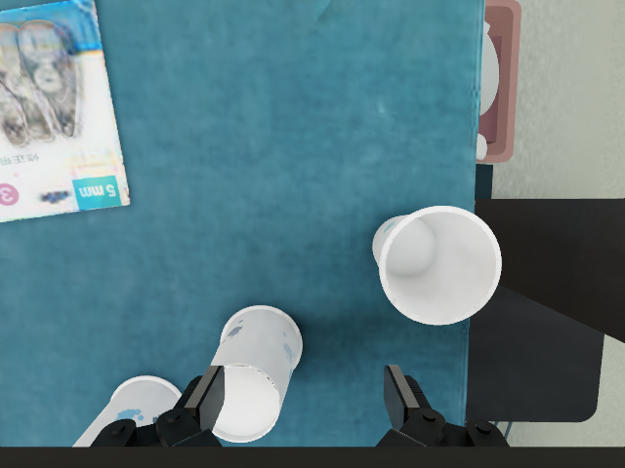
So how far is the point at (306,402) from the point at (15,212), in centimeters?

Roughly 30.7 cm.

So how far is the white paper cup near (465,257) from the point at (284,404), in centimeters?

Roughly 20.6 cm.

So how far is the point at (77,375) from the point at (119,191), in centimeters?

Roughly 17.7 cm.

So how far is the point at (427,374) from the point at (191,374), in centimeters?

Roughly 21.5 cm.

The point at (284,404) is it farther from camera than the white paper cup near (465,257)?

Yep.

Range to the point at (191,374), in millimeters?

Roughly 296 mm.

